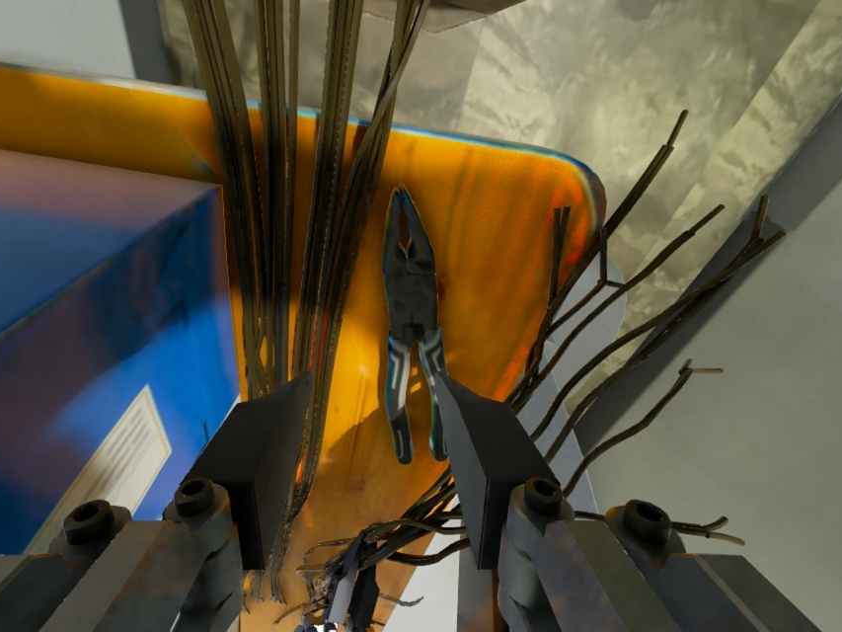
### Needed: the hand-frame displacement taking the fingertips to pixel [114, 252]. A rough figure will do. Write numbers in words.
left: nine centimetres / up: four centimetres / forward: one centimetre

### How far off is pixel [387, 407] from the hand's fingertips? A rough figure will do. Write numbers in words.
fifteen centimetres

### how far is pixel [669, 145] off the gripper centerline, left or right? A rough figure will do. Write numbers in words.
right: sixteen centimetres

